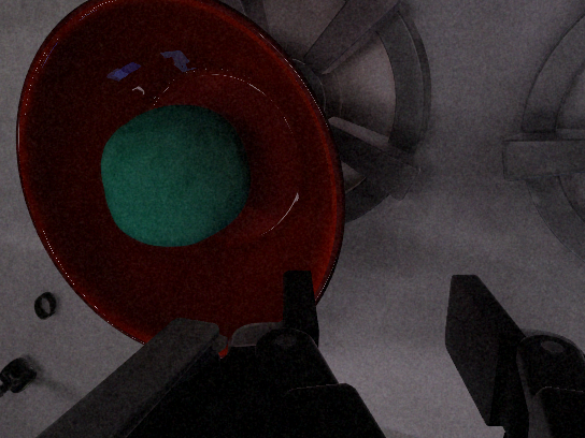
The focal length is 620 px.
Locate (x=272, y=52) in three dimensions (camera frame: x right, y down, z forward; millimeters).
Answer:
(-7, -59, 215)

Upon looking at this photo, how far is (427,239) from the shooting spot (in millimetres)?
299

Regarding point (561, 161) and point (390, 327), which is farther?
point (390, 327)

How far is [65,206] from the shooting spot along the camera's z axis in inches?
11.68

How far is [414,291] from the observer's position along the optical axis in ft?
1.02

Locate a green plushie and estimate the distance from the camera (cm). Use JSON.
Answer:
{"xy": [151, 186], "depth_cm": 24.7}

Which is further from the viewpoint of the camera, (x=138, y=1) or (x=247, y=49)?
(x=247, y=49)

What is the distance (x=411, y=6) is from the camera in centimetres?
26.9

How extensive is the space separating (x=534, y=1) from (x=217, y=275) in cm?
18.6

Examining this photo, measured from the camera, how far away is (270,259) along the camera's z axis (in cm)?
29.3

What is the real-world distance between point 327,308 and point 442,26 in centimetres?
15.4

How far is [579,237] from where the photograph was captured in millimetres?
260

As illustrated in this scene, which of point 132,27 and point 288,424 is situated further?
point 132,27

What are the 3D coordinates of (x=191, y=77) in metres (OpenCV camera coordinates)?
(-0.048, -0.067, 0.289)

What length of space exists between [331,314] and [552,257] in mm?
114

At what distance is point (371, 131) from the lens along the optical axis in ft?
0.93

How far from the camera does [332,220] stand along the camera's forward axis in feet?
0.74

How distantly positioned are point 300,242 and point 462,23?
0.12 meters
